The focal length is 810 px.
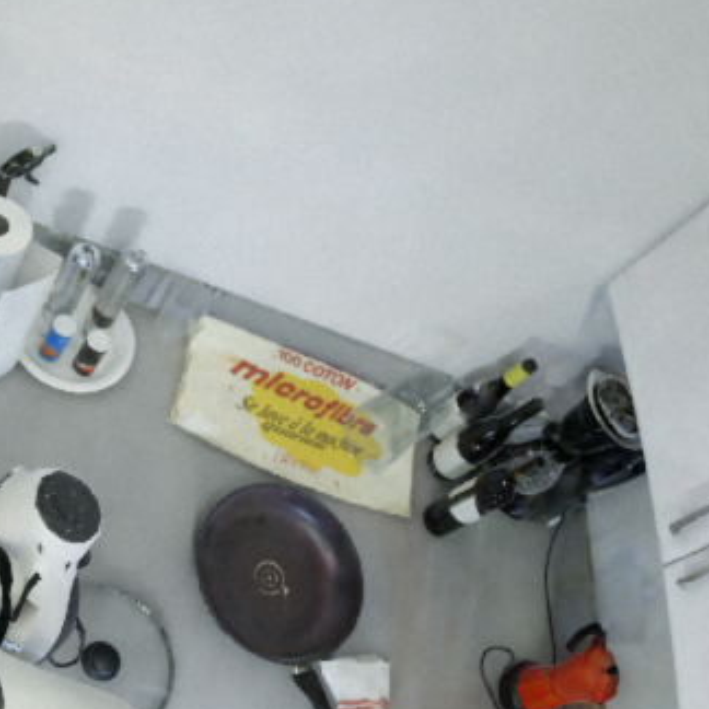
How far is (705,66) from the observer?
106.0cm

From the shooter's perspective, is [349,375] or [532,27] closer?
[532,27]

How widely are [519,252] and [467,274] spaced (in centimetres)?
10.5

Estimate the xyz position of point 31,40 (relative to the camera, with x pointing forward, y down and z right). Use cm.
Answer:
(100.0, -43.8, -43.2)

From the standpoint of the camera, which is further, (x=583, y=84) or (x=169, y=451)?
(x=169, y=451)

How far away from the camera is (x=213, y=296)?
1449 millimetres

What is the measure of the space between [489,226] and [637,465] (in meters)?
0.599

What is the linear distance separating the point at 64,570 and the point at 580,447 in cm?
116.9

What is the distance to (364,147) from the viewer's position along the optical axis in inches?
47.05

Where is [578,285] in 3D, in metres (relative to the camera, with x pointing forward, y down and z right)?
(1.465, -0.126, 0.416)

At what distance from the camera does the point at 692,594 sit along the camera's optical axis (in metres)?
1.078

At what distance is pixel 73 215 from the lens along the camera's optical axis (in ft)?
4.233

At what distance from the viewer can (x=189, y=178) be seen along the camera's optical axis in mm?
1235

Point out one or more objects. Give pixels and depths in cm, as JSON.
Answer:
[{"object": "printed dish cloth", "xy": [276, 427], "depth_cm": 149.4}]

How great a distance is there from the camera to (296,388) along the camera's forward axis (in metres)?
1.568

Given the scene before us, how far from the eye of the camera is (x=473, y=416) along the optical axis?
1.629 m

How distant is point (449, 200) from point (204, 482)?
622mm

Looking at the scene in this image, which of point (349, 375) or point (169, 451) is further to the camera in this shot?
point (349, 375)
